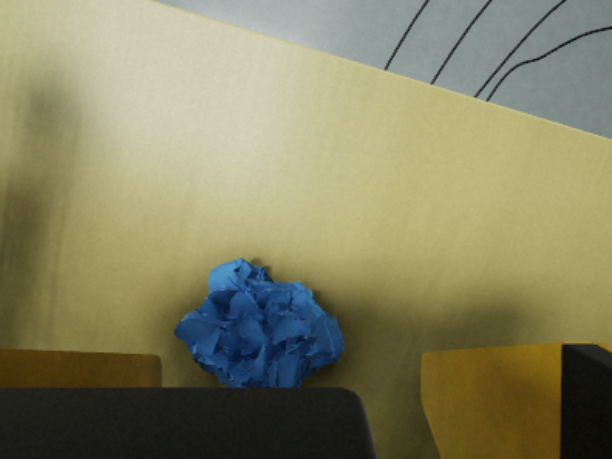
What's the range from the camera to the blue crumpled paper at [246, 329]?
around 11.3 centimeters

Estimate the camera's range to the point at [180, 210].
around 12.6 centimeters

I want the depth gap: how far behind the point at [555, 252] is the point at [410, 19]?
around 65.4 centimeters

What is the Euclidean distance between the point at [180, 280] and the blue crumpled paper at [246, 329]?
around 3.4 centimeters

